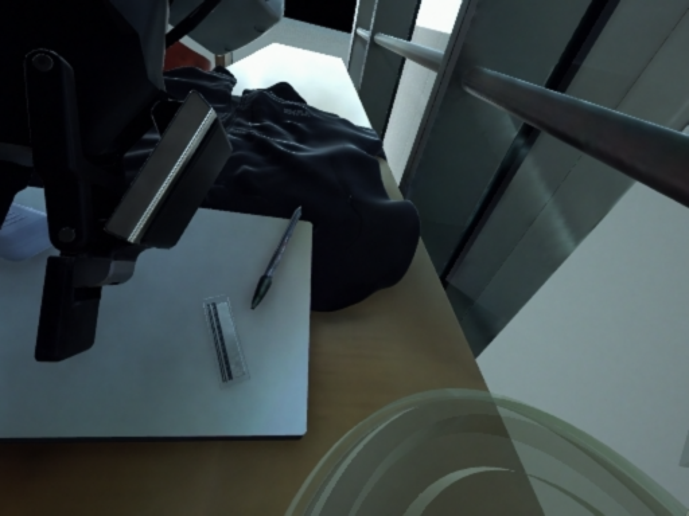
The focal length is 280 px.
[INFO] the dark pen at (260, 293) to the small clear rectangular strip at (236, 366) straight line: 0.054 m
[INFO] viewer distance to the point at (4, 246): 0.184 m
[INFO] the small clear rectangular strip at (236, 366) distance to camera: 0.170 m
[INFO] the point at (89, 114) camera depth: 0.104 m
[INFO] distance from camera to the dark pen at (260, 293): 0.208 m
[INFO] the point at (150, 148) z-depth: 0.349 m
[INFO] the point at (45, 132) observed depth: 0.094 m
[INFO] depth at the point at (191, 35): 0.181 m
